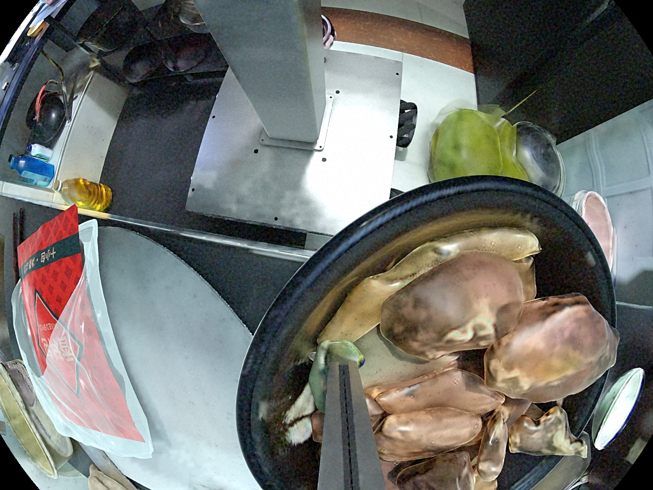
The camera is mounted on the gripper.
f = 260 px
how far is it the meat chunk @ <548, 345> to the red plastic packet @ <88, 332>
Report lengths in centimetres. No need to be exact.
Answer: Approximately 30 cm.
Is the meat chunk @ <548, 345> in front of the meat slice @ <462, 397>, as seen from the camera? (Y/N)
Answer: Y.
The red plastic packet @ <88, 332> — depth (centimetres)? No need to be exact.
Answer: Approximately 13 cm.
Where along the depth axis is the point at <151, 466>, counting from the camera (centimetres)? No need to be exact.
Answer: Approximately 17 cm.
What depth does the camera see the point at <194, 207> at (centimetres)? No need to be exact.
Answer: Approximately 66 cm.
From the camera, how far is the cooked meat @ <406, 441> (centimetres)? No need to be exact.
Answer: Approximately 12 cm.
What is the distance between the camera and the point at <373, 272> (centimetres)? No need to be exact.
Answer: Approximately 15 cm.
